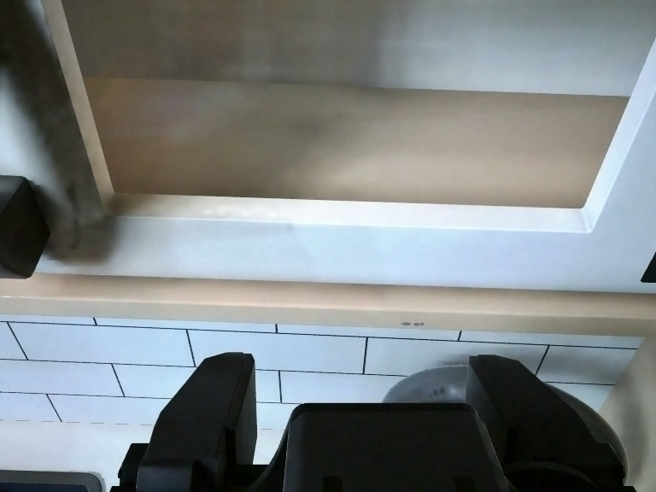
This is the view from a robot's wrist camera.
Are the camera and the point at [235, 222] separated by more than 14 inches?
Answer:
Nope.
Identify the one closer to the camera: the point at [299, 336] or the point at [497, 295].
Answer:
point at [497, 295]
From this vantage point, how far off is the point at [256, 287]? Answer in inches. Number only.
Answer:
7.2
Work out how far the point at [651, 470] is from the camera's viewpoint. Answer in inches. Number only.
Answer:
13.4
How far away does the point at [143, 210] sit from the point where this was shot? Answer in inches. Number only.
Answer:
6.6
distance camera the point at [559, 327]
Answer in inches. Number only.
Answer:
7.2
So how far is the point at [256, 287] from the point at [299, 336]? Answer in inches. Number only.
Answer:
7.2
